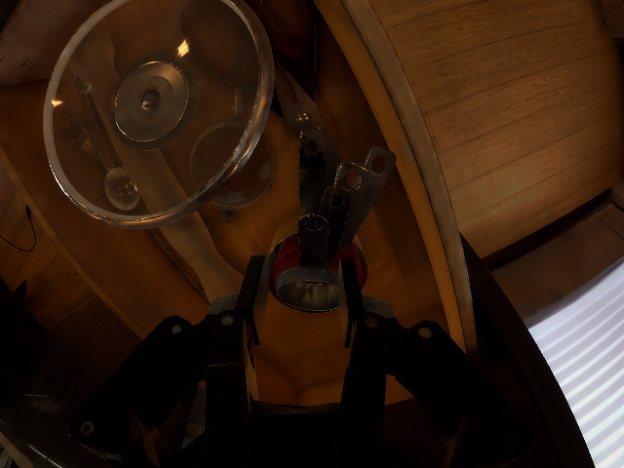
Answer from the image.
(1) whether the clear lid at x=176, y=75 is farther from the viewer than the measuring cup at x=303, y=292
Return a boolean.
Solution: False
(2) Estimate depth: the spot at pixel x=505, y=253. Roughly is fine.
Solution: Around 99 cm.
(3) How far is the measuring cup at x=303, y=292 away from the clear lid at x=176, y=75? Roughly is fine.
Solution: Around 20 cm.
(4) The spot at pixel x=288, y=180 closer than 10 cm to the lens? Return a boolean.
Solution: False
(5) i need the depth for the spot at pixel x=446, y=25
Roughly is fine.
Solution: Around 60 cm.
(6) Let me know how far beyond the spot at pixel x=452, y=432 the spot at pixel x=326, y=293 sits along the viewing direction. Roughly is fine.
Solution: Around 18 cm.
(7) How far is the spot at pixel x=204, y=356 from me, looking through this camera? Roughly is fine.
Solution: Around 9 cm.
